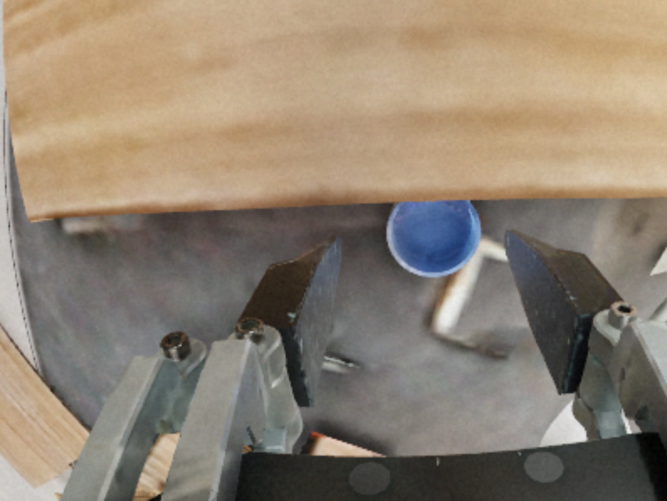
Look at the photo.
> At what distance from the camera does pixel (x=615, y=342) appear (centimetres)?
around 5.7 centimetres
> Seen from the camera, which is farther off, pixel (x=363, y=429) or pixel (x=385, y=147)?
pixel (x=363, y=429)
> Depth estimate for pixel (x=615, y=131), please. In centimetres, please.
around 9.6 centimetres
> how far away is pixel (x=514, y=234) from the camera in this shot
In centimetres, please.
around 11.4 centimetres
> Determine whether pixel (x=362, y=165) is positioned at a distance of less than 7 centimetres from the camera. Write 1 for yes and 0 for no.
0
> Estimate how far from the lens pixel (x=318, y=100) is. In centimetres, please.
around 10.7 centimetres
